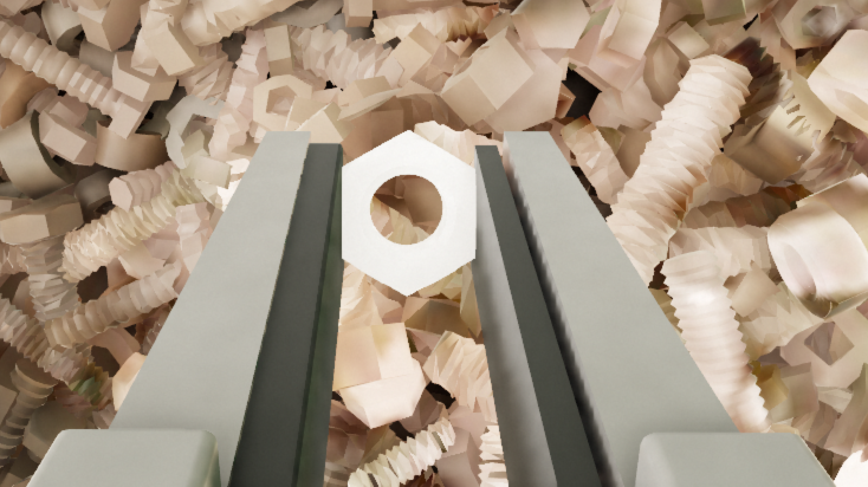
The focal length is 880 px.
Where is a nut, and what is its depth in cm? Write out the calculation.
Position in the image: (835, 268)
Opposite edges: (796, 208), (847, 310)
Span in the image = √((847 - 796)² + (310 - 208)²) = 114 px
True span ≈ 1.4 cm
Depth = focal length · true span / span in the image = 880 · 1.4 / 114 = 10.8 cm
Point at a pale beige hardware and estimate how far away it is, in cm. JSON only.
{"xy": [277, 6], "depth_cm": 13.9}
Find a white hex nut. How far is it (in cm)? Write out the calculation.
Position in the image: (418, 160)
Opposite edges: (408, 130), (408, 295)
Span in the image = 295 - 130 = 165 px
True span ≈ 1.5 cm
Depth = focal length · true span / span in the image = 880 · 1.5 / 165 = 8.0 cm
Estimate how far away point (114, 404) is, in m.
0.149
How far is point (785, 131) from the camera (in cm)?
13.8
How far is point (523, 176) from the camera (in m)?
0.071
